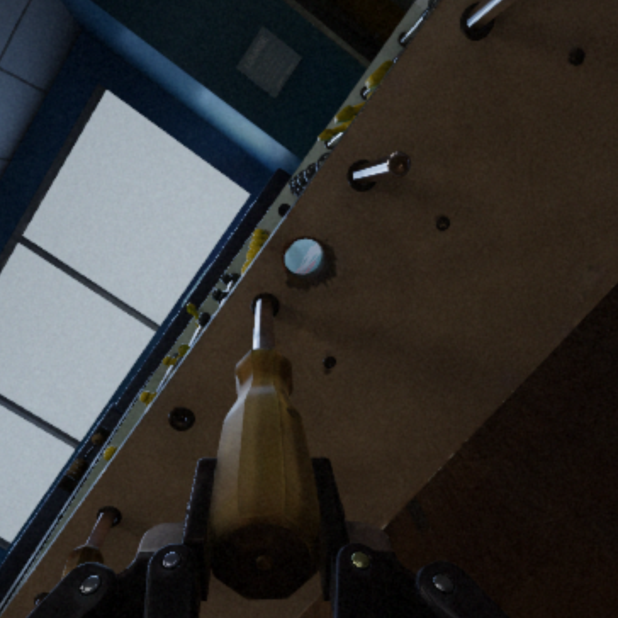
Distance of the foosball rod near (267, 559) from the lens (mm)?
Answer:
I'd say 111 mm.
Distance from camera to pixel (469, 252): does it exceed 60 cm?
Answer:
No
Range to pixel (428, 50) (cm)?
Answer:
Roughly 31.8 cm from the viewpoint.
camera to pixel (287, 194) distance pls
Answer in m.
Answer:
Its depth is about 1.008 m.
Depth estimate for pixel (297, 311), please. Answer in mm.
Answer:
Pixel (297, 311) sits about 370 mm away.
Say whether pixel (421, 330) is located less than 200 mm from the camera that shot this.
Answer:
No
